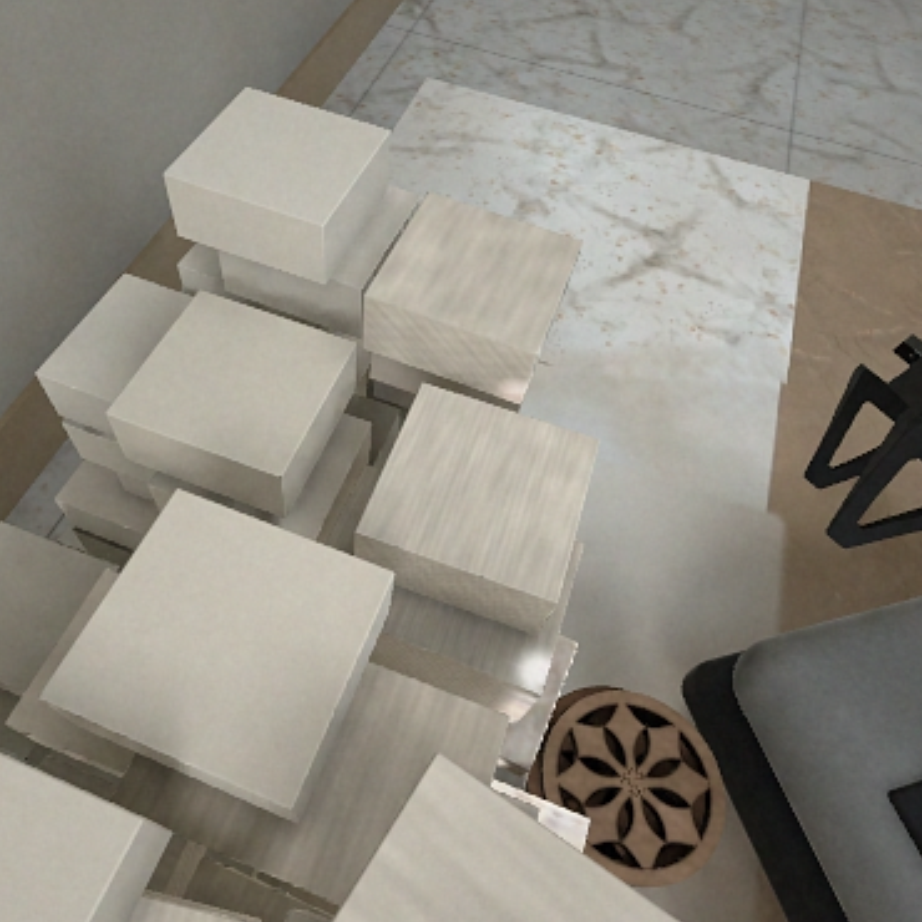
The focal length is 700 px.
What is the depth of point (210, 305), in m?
0.403
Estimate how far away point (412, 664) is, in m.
0.373
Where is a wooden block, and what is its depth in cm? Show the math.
Position in the image: (220, 375)
Endpoints: (142, 364), (331, 434)
Span in the image = √((331 − 142)² + (434 − 364)²) = 202 px
Actual span ≈ 10.8 cm
Distance from the camera = focal length × actual span ÷ span in the image = 700 × 10.8 ÷ 202 = 37.4 cm
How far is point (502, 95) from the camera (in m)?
1.317
